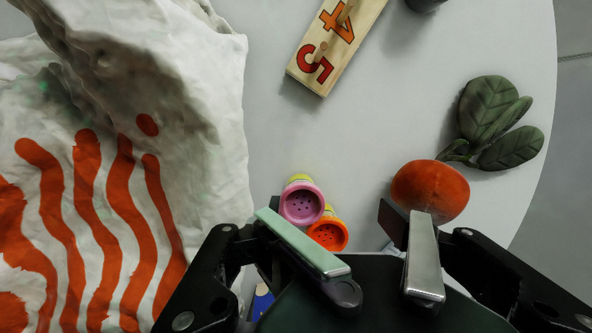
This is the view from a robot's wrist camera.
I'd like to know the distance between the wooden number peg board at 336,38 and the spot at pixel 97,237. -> 13.3 inches or so.
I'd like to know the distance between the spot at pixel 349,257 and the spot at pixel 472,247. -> 2.6 inches or so.
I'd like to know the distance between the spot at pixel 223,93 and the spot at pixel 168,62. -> 1.6 inches or so.
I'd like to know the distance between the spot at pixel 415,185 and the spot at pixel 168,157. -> 9.8 inches or so.
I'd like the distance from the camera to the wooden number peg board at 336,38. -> Close to 8.1 inches.
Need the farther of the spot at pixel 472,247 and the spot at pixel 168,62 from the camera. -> That's the spot at pixel 168,62.
